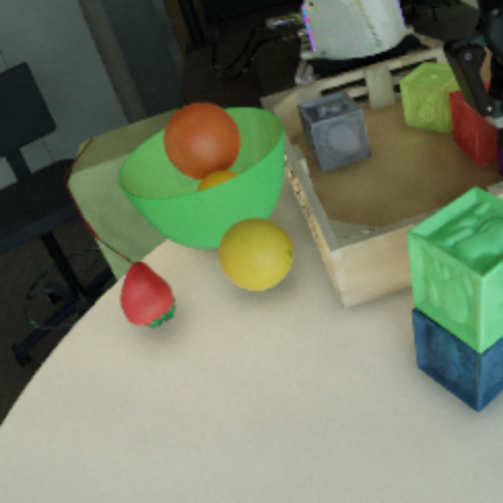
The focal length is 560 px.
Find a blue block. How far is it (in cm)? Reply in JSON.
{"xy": [462, 378], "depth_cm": 29.2}
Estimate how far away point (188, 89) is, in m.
0.996
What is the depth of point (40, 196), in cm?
182.6
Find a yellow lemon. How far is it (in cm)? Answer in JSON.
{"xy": [262, 254], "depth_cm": 40.6}
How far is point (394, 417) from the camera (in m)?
0.308
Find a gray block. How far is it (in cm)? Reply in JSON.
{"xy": [322, 122], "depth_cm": 51.2}
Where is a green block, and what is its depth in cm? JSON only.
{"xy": [477, 287], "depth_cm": 23.9}
